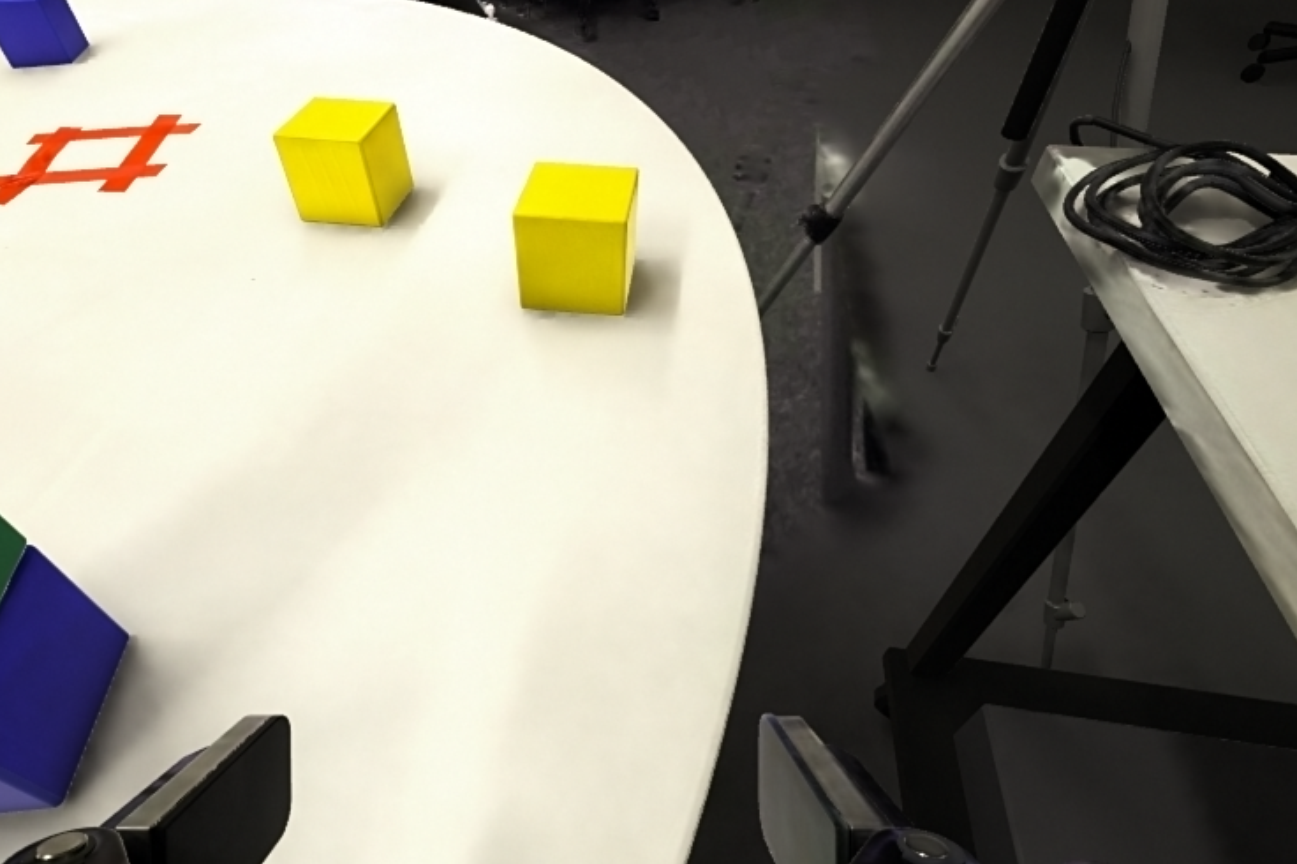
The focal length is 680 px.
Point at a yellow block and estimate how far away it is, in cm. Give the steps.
Pixel: (365, 173)
Edge pixels: (328, 97), (357, 225)
Apparent size = √((357 − 328)² + (225 − 97)²) = 131 px
Physical size ≈ 7.1 cm
Distance from the camera = focal length × physical size ÷ apparent size = 680 × 7.1 ÷ 131 = 36.9 cm
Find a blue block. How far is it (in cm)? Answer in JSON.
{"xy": [6, 732], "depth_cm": 16.3}
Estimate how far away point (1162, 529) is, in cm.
109.1
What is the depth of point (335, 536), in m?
0.236
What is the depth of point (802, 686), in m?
0.935
